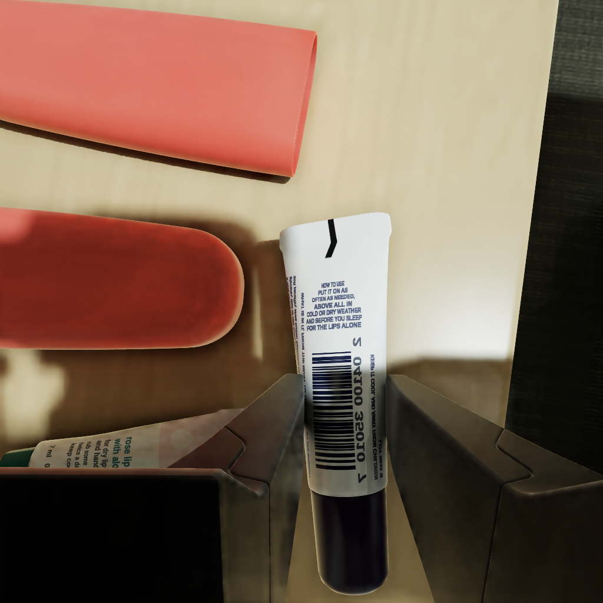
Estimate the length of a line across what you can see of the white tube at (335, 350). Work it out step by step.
Physical span ~ 8.2 cm
Edge pixels: (335, 218), (335, 592)
Apparent span = 592 - 218 = 374 px
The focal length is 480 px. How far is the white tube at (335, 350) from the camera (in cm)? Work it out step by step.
Depth = focal length * physical span / apparent span = 480 * 8.2 / 374 = 10.5 cm
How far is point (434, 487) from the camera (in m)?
0.078
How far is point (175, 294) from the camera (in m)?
0.128
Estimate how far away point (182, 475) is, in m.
0.035
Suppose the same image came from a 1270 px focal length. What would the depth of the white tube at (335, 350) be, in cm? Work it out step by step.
Depth = focal length * physical span / apparent span = 1270 * 8.2 / 374 = 27.8 cm
